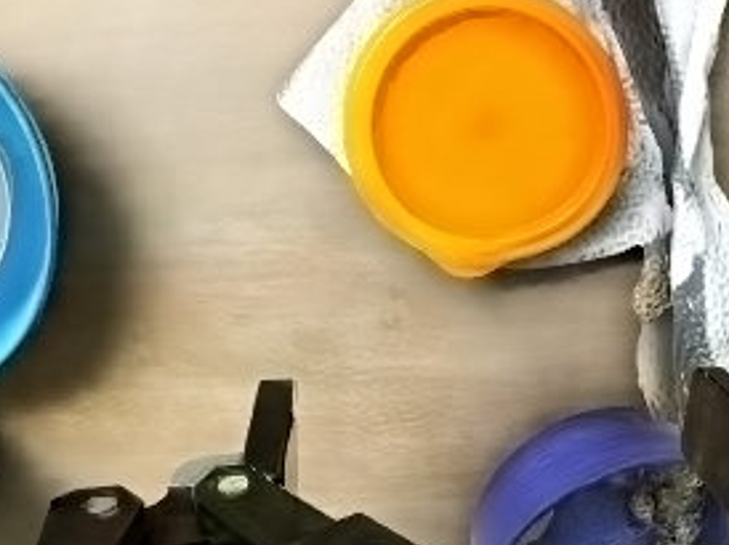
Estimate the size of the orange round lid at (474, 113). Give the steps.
Real size ≈ 7.9 cm
Edges: (383, 22), (586, 225)
Size in the image = √((586 - 383)² + (225 - 22)²) = 287 px
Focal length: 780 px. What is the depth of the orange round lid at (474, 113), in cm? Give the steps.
Distance from the camera = focal length · real size / size in the image = 780 · 7.9 / 287 = 21.5 cm
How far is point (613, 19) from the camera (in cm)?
22.1
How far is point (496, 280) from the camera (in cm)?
25.3
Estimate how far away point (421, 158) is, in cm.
21.0
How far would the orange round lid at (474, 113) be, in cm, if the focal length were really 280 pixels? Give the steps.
Distance from the camera = focal length · real size / size in the image = 280 · 7.9 / 287 = 7.7 cm
